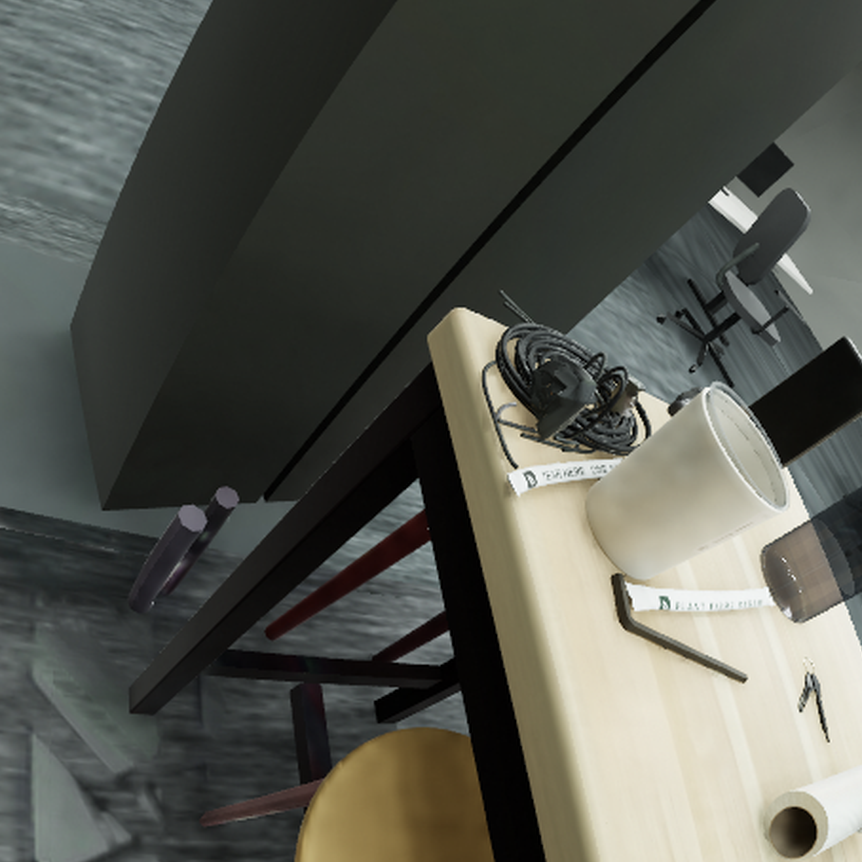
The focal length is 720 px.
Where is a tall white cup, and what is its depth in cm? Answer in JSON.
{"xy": [676, 471], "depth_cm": 43.3}
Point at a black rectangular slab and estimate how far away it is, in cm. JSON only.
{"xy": [847, 393], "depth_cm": 61.5}
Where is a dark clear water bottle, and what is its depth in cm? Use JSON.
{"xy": [842, 555], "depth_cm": 57.8}
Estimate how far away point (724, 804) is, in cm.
43.1
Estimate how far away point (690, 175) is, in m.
1.069
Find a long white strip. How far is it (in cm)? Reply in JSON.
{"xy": [657, 597], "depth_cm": 49.0}
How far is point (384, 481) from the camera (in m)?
0.654
